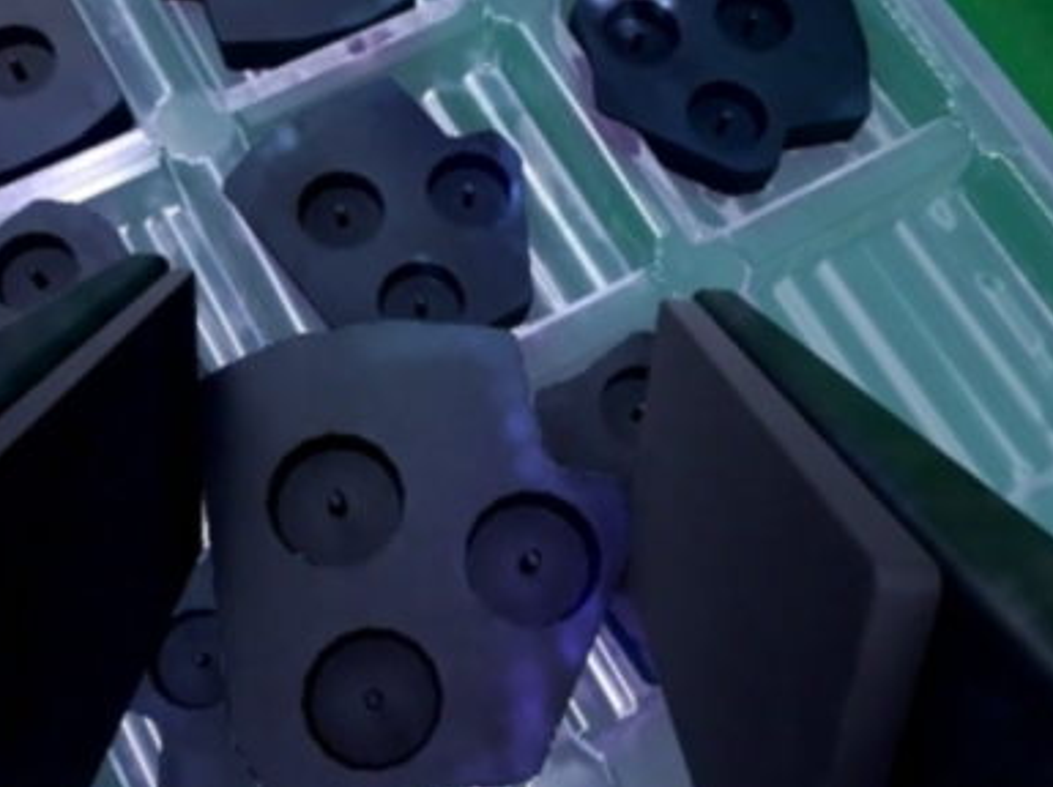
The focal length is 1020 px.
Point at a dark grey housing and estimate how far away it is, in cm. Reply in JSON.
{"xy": [408, 531], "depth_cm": 9.9}
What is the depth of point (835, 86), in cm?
16.6
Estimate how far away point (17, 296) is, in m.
0.153
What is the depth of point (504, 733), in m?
0.094
